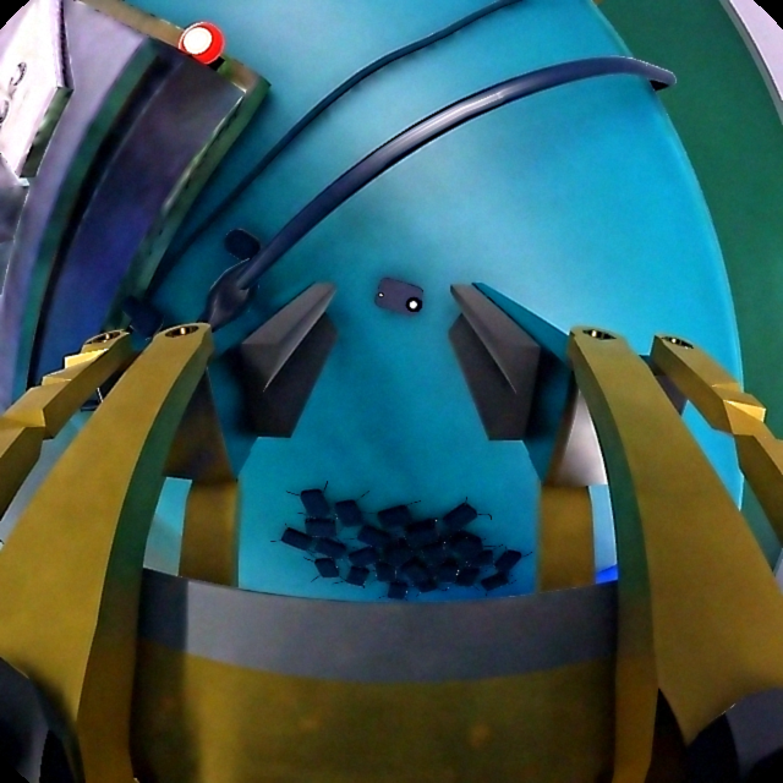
The off-center distance of the thin black cable at <504, 4> from the gripper centerline is 5cm right.
Projected onto the approach axis, the distance from the fingertips to the thin black cable at <504, 4> comes to 2cm.
Compared with the fingertips, the dark electronic component at <315, 498> sits off to the side by 4cm left.
The distance from the fingertips to the small dark block at <400, 299> is 2cm.
